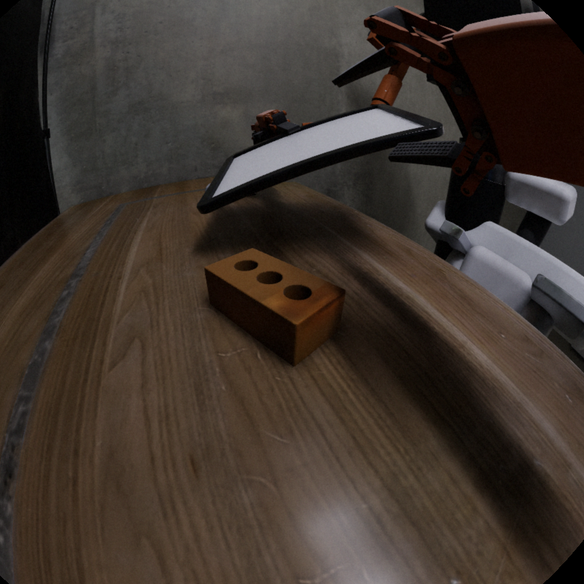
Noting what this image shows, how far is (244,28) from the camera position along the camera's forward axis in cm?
59.2

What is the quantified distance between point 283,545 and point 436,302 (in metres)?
0.238

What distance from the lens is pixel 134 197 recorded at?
2.095ft

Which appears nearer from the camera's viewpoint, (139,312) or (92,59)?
(139,312)

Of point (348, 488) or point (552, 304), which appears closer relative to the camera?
point (348, 488)

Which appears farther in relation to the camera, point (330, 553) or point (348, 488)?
point (348, 488)

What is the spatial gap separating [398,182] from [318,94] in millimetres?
560

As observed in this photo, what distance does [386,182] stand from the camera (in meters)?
1.116

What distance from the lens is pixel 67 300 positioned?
226 mm

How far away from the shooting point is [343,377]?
0.550 feet

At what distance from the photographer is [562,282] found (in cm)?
34.1

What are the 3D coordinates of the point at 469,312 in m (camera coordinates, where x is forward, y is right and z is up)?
(0.229, 0.177, -0.019)

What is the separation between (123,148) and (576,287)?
1.236 metres

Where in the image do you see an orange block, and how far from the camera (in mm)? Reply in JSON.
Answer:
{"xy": [247, 284], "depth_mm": 188}

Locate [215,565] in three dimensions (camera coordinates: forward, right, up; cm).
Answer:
(7.0, -3.0, -11.8)

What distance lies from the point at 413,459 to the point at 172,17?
1134 mm

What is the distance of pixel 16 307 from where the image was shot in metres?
0.208

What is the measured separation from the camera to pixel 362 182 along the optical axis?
42.33 inches

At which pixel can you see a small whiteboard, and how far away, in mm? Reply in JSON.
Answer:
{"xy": [285, 155], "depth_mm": 303}
